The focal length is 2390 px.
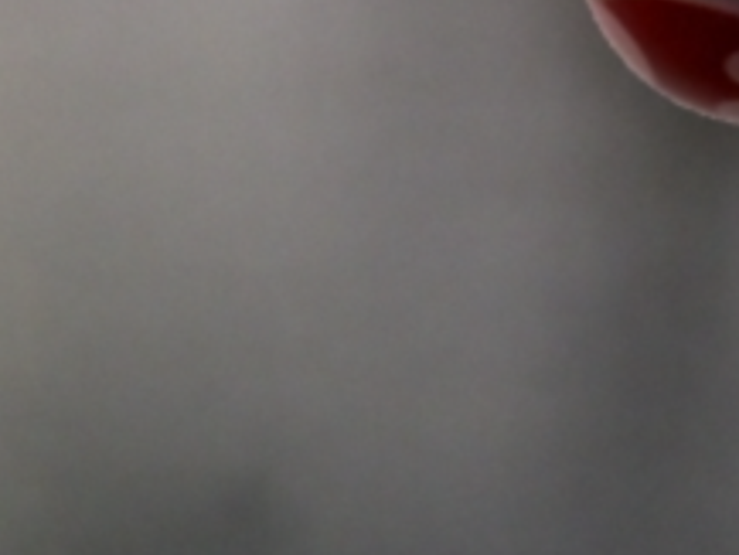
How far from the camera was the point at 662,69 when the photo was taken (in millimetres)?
145

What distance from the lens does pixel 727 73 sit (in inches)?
5.58

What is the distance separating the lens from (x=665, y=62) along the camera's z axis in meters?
0.144

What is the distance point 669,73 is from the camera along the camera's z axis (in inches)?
5.69

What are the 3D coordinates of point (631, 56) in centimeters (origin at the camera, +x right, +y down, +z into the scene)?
(1.6, -1.4, 14.7)

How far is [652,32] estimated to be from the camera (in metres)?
0.143

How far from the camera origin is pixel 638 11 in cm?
14.2

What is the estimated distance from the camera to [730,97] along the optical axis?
144mm

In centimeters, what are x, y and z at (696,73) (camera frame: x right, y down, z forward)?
(2.0, -1.2, 14.3)

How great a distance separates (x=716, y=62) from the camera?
0.463 feet

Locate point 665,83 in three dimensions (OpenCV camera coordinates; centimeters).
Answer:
(1.8, -1.2, 14.6)

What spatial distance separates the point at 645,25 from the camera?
0.143 m
